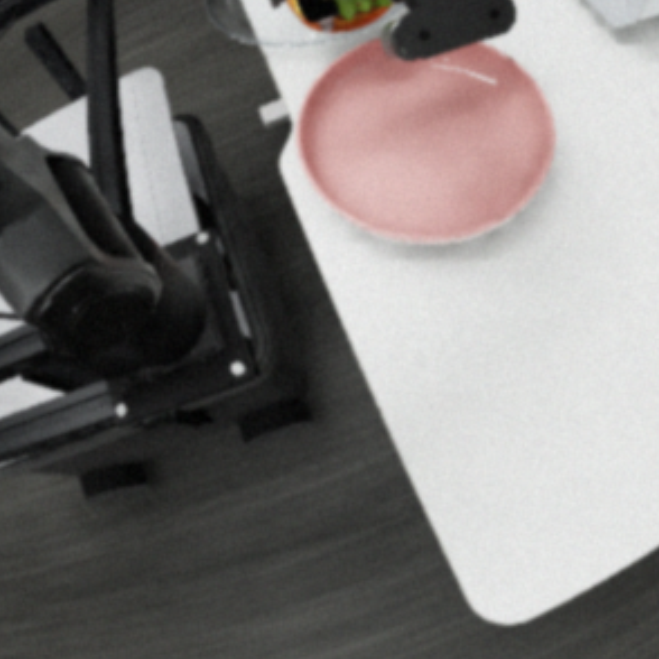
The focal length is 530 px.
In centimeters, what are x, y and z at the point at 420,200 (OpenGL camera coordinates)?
(7.0, 9.9, -39.6)

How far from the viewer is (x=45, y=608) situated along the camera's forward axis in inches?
43.44

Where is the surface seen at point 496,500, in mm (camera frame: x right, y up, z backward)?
(110, -119, -337)

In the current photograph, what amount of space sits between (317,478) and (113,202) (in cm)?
78.5

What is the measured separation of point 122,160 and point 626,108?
19.51 inches

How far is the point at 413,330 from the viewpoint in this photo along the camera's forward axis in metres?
0.38

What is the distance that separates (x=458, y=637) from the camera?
0.96 metres

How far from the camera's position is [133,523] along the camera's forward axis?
1129 mm

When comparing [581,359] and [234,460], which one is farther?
[234,460]

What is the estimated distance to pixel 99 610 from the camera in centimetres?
108.5

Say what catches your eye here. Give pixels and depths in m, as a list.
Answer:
- pink plate (429, 133): 0.410 m

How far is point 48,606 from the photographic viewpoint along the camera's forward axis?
110.4 cm

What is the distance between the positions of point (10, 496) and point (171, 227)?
101.6 cm

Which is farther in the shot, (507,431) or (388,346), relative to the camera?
(388,346)

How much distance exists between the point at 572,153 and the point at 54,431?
478 mm

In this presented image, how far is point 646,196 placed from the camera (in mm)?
371

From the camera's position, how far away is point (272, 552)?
1.07 m

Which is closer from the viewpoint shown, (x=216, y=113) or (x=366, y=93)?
(x=366, y=93)
